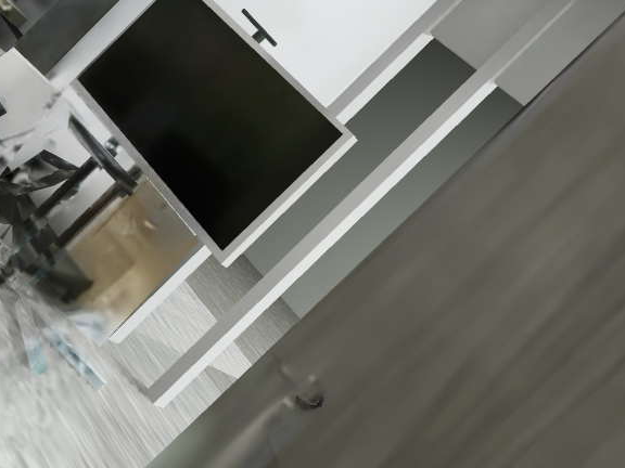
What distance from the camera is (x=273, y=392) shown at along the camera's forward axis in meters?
1.36

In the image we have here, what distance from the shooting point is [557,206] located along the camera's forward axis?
4.264 feet

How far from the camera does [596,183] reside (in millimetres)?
1291

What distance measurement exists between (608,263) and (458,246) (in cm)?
21.7

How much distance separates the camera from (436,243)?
134.8 cm

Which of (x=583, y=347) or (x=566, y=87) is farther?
(x=566, y=87)

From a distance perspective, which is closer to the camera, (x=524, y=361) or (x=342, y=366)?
(x=524, y=361)

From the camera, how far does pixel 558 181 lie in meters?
1.31

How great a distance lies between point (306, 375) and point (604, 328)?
0.45 metres

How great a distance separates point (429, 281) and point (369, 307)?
101 millimetres

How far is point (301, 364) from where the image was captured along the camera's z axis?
4.452 ft

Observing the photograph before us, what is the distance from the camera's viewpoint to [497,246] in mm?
1311

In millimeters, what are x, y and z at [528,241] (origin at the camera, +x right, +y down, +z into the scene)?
(321, 10, 1296)

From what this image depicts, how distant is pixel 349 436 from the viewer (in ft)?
4.23

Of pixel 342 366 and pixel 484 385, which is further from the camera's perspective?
pixel 342 366

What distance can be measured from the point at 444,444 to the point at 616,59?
64.6cm

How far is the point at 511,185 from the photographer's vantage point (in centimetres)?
133.7

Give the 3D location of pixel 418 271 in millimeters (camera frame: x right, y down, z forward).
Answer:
(163, 58, 1342)

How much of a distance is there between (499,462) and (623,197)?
42.0cm

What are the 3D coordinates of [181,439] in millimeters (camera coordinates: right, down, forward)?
(-210, 331, 1385)

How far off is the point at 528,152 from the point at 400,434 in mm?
474
